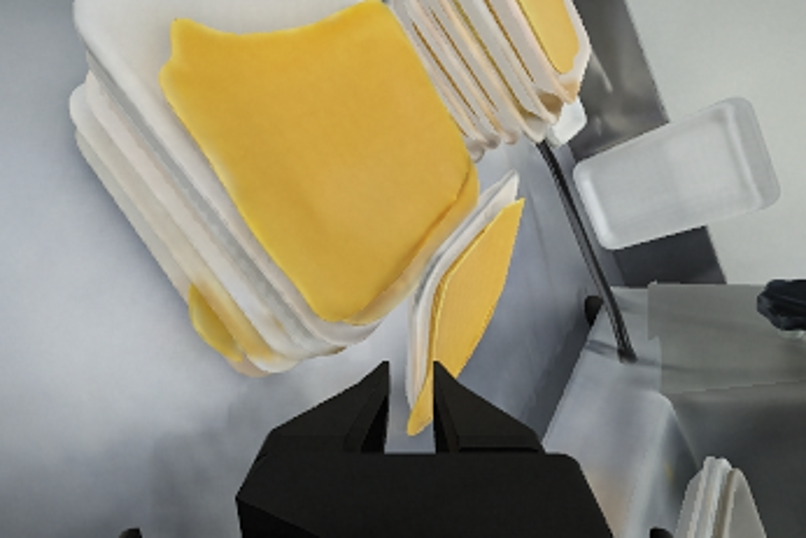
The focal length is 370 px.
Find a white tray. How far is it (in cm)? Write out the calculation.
Location: (713, 143)
Edges: (659, 128), (692, 227)
Span in pixels = √((692 - 659)² + (227 - 128)²) = 104 px
Physical span ≈ 13.9 cm
Distance from the camera = focal length × physical span / span in pixels = 370 × 13.9 / 104 = 49.5 cm
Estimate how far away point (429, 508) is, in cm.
7.0
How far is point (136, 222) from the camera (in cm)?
14.2
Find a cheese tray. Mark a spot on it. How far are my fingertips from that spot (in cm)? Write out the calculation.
Where the fingertips would meet: pixel (411, 375), depth ≈ 16.0 cm
Cheese tray: pixel (481, 289), depth ≈ 26.8 cm
Ahead = object depth - fingertip depth = 26.8 - 16.0 = 10.8 cm
Right of the fingertips ≈ 4.7 cm
Down from the fingertips ≈ -2.5 cm
Straight-line distance = √(ahead² + right² + down²) = √(10.8² + 4.7² + (-2.5)²) = 12.0 cm
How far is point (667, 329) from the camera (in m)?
0.342
